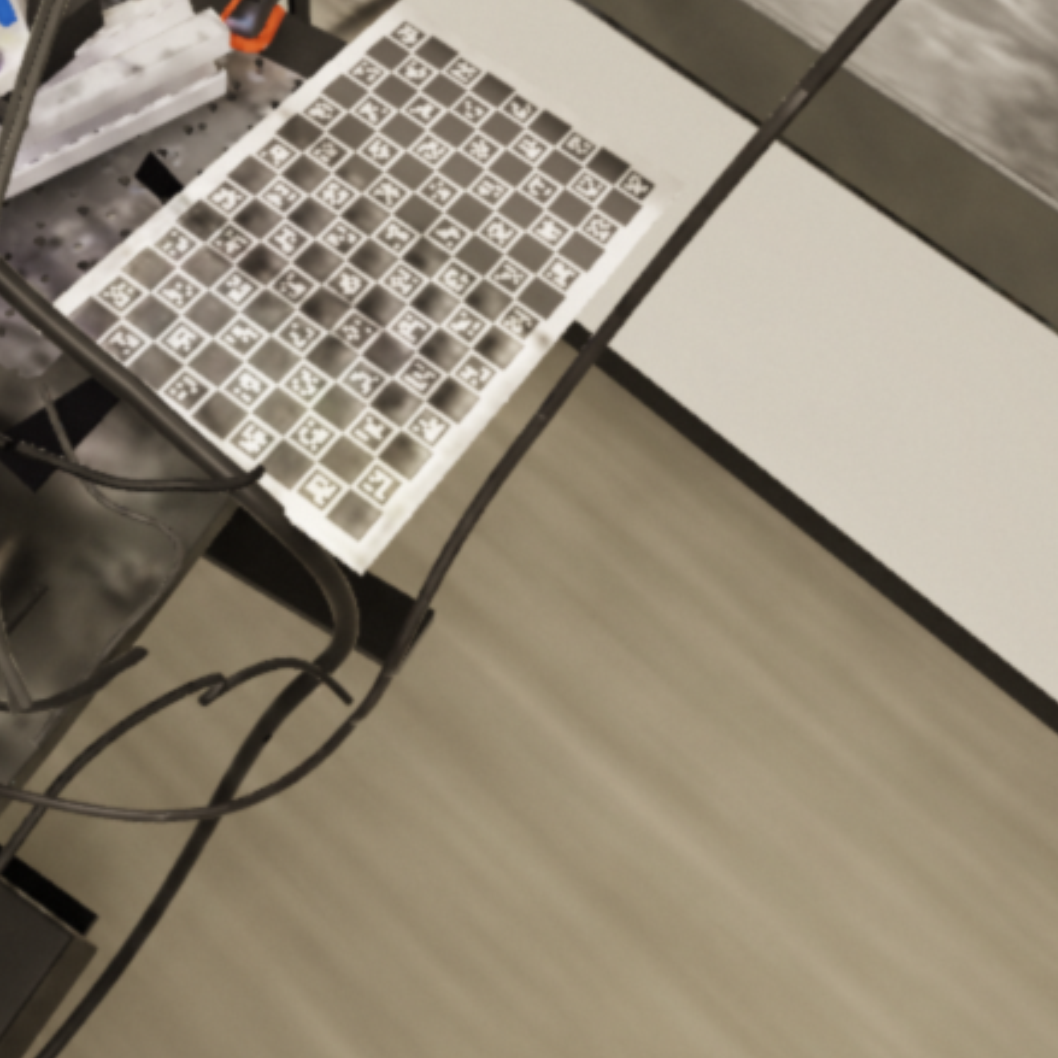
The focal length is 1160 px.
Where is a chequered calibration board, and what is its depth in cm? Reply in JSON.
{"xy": [410, 227], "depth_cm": 61.2}
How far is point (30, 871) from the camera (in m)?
1.032
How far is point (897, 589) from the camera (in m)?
1.415
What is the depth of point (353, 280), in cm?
59.2
